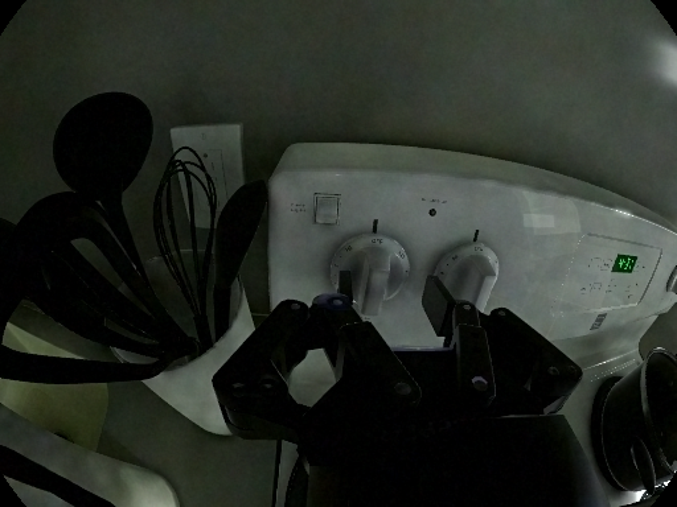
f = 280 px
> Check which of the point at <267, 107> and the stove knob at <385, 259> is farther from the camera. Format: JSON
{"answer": "point at <267, 107>"}
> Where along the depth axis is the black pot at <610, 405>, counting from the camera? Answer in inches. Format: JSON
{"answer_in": 9.2}
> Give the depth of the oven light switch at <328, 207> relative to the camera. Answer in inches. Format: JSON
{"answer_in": 6.5}
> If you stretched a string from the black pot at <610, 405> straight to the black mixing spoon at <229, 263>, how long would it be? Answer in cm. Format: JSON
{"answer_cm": 55.3}
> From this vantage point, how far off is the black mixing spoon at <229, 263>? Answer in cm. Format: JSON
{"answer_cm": 17.5}
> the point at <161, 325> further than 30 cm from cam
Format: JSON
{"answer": false}
